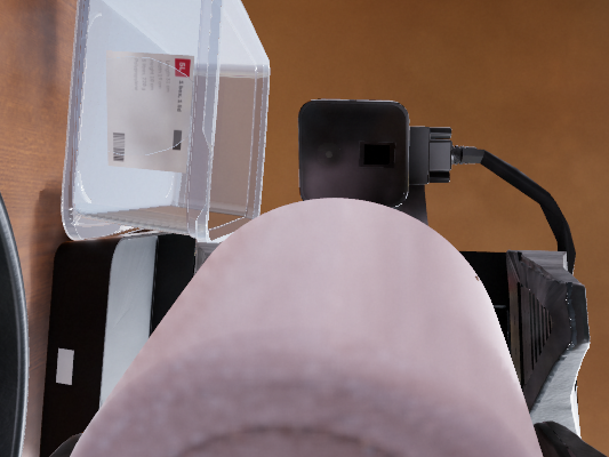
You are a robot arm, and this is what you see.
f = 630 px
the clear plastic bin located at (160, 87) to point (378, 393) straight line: 15.3 inches
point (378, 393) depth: 2.4 inches
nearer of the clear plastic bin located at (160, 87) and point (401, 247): point (401, 247)
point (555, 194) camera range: 35.2 inches
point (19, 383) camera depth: 13.8 inches
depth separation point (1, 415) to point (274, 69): 22.4 inches
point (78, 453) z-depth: 2.6 inches
